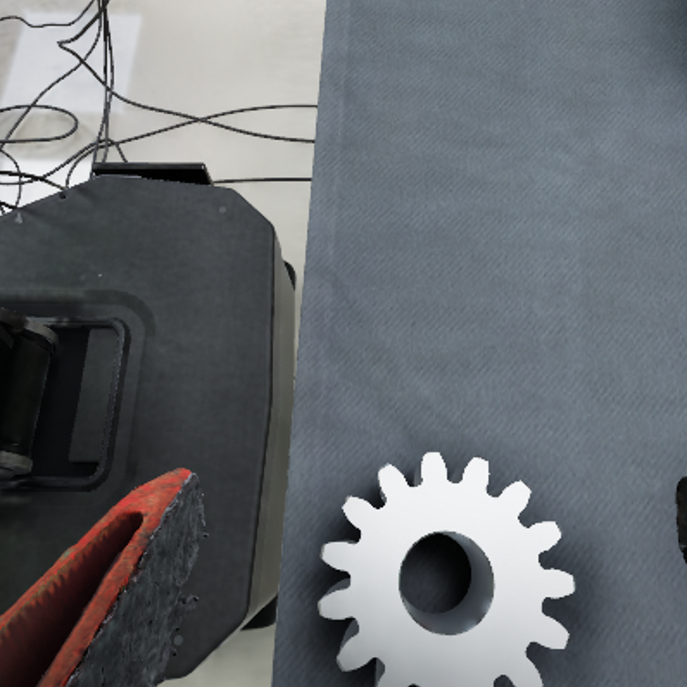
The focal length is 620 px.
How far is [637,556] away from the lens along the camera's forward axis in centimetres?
12.5

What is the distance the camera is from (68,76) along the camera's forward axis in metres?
1.270

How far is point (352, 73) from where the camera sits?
163mm

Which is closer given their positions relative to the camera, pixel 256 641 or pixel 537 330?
pixel 537 330

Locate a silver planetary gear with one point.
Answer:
[399, 649]

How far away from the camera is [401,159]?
15.4 cm

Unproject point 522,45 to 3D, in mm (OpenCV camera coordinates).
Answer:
(49, -82, 163)

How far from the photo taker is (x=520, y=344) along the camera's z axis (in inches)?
5.47

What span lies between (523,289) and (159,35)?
138.0 cm

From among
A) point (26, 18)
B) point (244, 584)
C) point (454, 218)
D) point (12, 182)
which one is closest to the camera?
point (454, 218)

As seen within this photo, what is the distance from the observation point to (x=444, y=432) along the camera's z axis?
0.441 feet

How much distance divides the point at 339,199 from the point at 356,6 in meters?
0.062

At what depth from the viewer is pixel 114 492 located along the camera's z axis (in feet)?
2.351

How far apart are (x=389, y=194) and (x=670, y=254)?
0.228 ft

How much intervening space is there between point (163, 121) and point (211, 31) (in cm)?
23.8

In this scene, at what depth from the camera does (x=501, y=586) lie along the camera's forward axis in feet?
0.334

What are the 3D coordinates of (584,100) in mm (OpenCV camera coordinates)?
(64, -64, 157)

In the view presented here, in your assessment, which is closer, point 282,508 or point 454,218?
point 454,218
